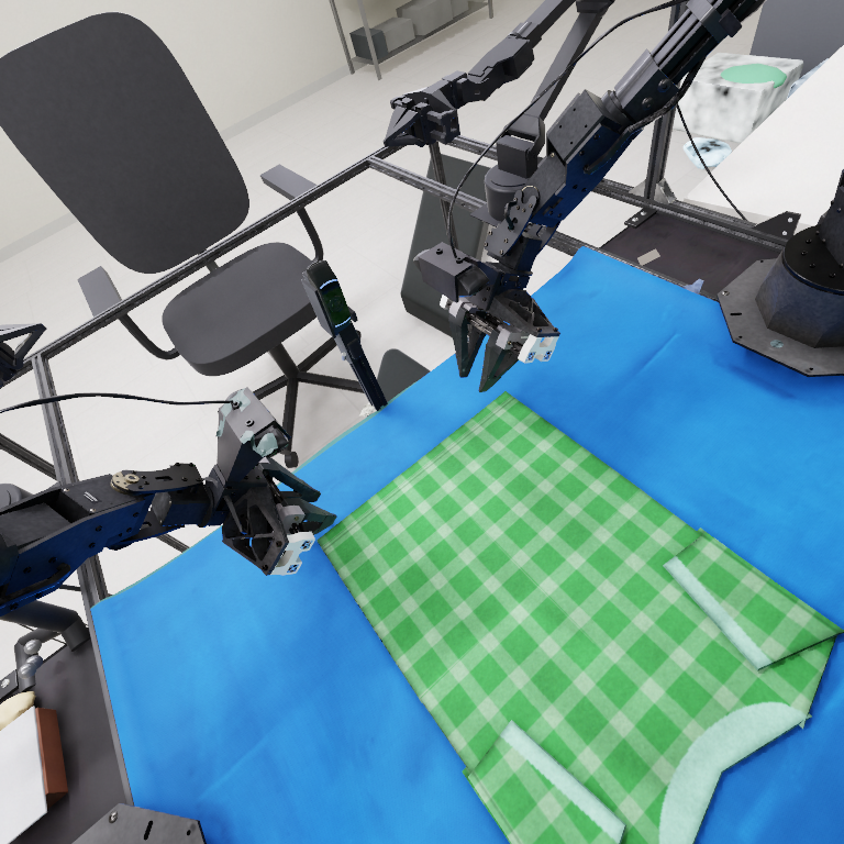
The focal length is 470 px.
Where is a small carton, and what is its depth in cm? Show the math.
Pixel: (52, 761)
Edges: (46, 709), (57, 800)
Span in pixels = √((57 − 46)² + (800 − 709)²) = 92 px
Real span ≈ 9.3 cm
Depth = focal length × real span ÷ span in pixels = 470 × 9.3 ÷ 92 = 47.5 cm
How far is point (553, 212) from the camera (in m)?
0.47
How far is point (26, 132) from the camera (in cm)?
114.0
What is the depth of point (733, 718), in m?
0.38
